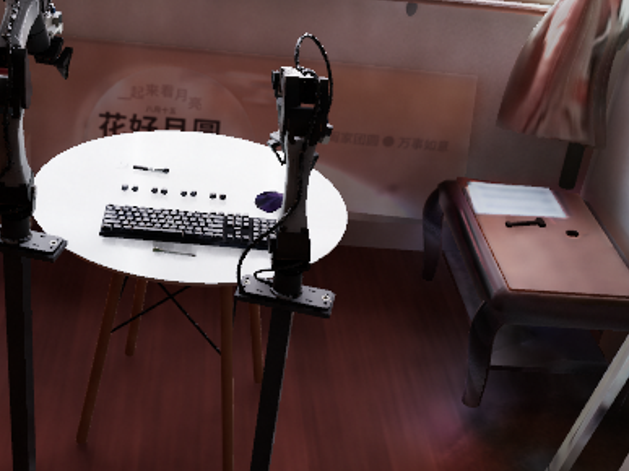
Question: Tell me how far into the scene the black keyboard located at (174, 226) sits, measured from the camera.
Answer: approximately 2.18 metres

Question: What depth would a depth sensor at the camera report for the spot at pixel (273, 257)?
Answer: approximately 1.95 metres

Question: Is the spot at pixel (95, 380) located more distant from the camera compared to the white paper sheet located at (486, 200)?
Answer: nope

